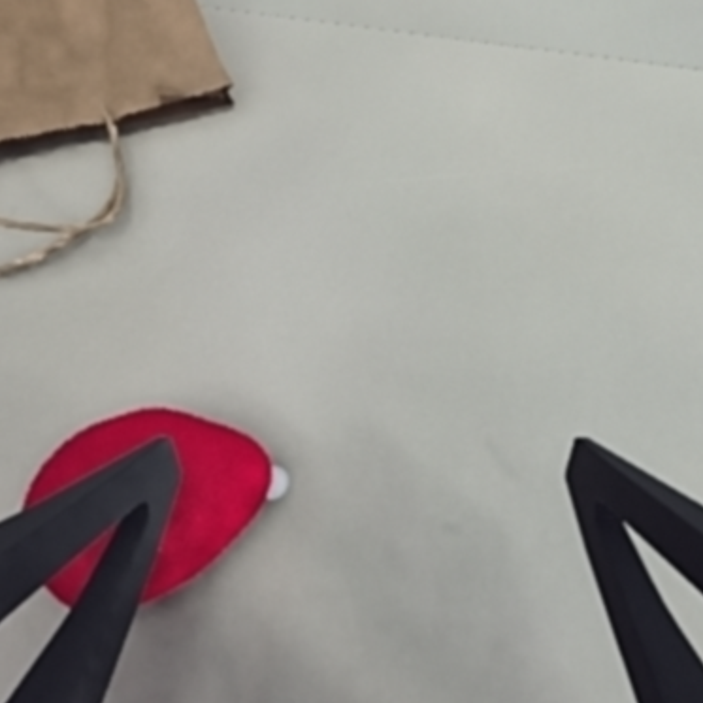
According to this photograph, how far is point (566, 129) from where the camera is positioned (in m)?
0.236

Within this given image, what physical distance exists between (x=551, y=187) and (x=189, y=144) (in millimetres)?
215

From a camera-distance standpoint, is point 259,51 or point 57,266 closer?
point 57,266

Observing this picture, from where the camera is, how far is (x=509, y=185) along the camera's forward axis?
0.727 feet

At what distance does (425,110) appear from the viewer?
0.823ft

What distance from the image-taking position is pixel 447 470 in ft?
0.550

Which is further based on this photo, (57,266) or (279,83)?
(279,83)

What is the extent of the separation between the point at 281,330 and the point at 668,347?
0.177 m

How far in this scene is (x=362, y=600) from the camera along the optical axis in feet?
0.506

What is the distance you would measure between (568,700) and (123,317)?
229mm

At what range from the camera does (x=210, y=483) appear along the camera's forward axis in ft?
0.480

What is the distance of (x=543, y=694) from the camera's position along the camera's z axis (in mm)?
139

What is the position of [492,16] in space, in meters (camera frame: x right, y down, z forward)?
(0.109, -0.256, 0.287)

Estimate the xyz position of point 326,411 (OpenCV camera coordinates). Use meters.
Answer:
(-0.008, 0.024, 0.181)

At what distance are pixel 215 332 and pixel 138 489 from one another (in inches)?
4.47

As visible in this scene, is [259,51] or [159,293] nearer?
[159,293]

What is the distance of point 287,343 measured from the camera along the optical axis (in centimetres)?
19.5
